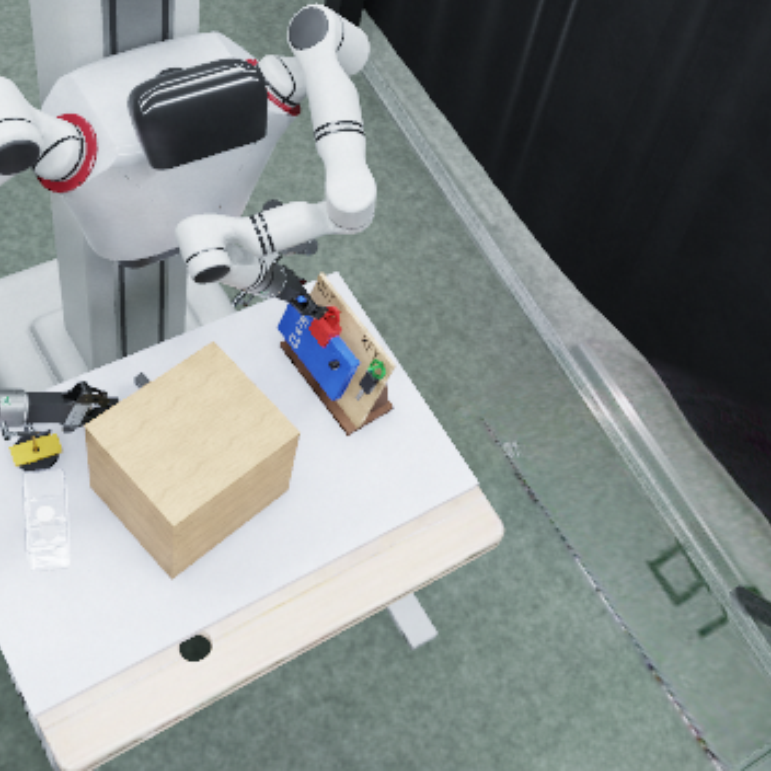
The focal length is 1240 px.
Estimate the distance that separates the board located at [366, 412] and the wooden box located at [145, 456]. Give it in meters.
0.43

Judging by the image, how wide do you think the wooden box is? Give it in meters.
0.31

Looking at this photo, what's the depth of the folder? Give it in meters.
2.11

